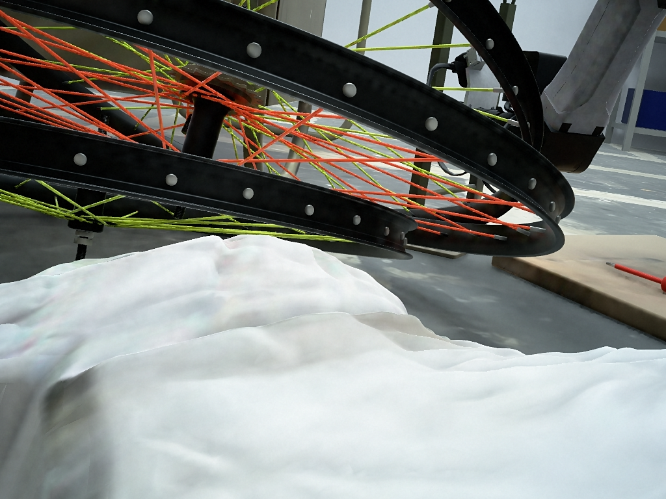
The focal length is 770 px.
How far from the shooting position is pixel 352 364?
12.73 inches

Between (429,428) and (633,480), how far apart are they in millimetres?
69

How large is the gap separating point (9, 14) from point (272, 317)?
836mm

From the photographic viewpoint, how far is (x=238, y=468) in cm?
26.7

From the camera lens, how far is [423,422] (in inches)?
11.08

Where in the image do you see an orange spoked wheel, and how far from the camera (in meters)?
[206,28], 0.342 meters

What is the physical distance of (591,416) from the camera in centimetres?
27.2

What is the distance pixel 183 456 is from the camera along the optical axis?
271mm

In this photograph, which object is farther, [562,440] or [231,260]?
[231,260]

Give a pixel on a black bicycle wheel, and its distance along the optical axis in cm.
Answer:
(528,108), 56.5 cm

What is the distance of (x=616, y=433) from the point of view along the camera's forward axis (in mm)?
264

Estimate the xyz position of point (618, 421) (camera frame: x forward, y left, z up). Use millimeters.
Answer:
(269, -99, -60)

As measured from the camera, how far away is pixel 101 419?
0.292 m

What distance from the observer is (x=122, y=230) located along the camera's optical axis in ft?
3.057

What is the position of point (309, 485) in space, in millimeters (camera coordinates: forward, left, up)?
(255, 8, -78)

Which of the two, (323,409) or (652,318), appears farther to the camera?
(652,318)

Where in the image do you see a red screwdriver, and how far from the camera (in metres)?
[640,273], 0.920 metres

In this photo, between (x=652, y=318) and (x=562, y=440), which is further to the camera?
(x=652, y=318)

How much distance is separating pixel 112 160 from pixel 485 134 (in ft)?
0.664

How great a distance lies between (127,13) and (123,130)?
2.005 ft
